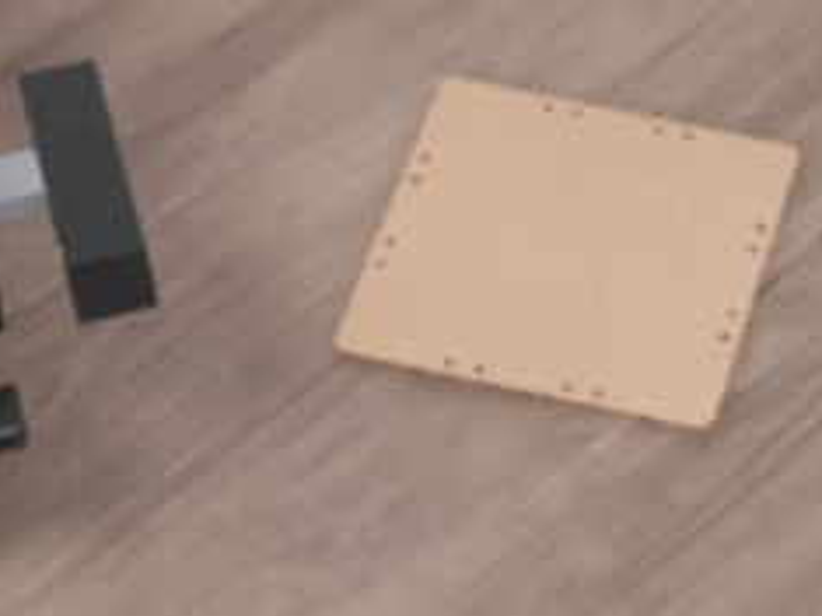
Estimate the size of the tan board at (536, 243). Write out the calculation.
Actual span ≈ 14.8 cm
Endpoints: (388, 212), (755, 290)
Apparent span = √((755 - 388)² + (290 - 212)²) = 375 px
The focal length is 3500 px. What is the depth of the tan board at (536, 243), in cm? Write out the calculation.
Distance = focal length · actual span / apparent span = 3500 · 14.8 / 375 = 138.1 cm
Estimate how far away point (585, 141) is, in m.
1.39
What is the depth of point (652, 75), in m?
1.42
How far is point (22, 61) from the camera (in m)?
1.42
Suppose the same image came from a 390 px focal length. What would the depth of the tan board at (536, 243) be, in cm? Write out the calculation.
Distance = focal length · actual span / apparent span = 390 · 14.8 / 375 = 15.4 cm
